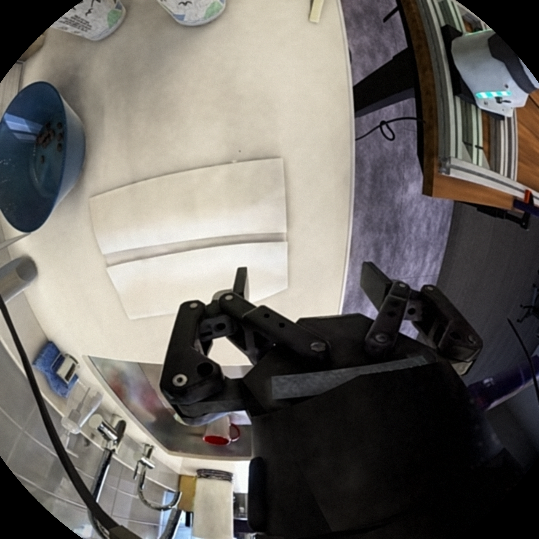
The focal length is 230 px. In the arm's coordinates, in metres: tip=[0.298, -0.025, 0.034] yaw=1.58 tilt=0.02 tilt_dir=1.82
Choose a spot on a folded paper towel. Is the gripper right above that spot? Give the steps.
Folded paper towel: at (217, 224)
Spot straight below the gripper: (289, 236)
Error right in the picture ≈ -0.077 m
Error up in the picture ≈ 0.020 m
Picture right, in the arm's axes = (cos(yaw), sin(yaw)) = (cos(1.58), sin(1.58)) = (-0.009, 1.000)
Picture up, in the arm's axes = (-sin(yaw), cos(yaw)) = (-1.000, -0.009)
Move = error right * picture right + error up * picture up = -0.077 * (-0.009, 1.000) + 0.020 * (-1.000, -0.009) = (-0.019, -0.077) m
New position = tip + move = (0.298, -0.025) + (-0.019, -0.077) = (0.279, -0.102) m
Length of the move = sqrt((-0.019)^2 + (-0.077)^2) = 0.079 m
Lined up (within 0.02 m)? 0.079 >= 0.02, so no
